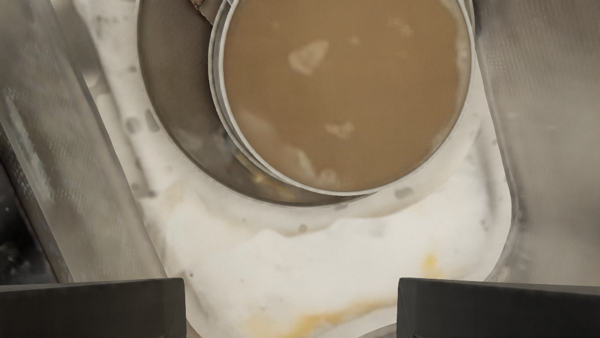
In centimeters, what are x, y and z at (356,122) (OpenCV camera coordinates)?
(3.9, -3.2, 35.6)

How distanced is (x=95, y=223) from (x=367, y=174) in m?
0.187

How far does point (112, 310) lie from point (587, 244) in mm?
405

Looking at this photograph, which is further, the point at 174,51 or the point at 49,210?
the point at 174,51

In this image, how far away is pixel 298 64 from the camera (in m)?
0.343

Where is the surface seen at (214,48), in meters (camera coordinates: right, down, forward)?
(-0.062, -0.087, 0.378)

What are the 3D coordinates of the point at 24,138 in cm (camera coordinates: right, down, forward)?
(-15.3, -1.7, 28.9)

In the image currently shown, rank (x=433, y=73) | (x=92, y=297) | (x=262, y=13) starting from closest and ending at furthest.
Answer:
(x=92, y=297) < (x=262, y=13) < (x=433, y=73)

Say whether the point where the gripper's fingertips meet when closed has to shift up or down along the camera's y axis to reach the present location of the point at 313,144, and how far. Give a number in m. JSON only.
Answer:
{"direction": "up", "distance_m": 0.046}

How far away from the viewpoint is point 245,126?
346 mm

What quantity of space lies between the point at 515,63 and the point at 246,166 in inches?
8.83

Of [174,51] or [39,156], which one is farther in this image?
[174,51]

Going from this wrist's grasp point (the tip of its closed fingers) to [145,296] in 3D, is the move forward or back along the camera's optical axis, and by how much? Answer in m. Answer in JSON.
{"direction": "back", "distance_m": 0.027}

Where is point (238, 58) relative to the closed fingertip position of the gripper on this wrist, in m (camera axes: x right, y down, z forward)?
(-0.038, -0.101, 0.229)

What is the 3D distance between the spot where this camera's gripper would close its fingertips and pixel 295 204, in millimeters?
309

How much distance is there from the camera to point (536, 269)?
17.48 inches

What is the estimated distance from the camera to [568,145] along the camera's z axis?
37.7 centimetres

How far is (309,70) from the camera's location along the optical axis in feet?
1.132

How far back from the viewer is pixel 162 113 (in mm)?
391

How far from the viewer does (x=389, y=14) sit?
34.5 centimetres

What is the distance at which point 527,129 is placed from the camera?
421mm

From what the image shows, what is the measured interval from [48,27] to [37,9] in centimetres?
1.4

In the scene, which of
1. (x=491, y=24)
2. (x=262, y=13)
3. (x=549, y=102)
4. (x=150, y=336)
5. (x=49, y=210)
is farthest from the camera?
(x=491, y=24)

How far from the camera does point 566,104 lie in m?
0.364

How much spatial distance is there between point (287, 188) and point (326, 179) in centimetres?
6.1

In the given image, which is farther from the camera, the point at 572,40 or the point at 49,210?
the point at 572,40

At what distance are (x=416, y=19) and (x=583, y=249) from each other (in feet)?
0.714
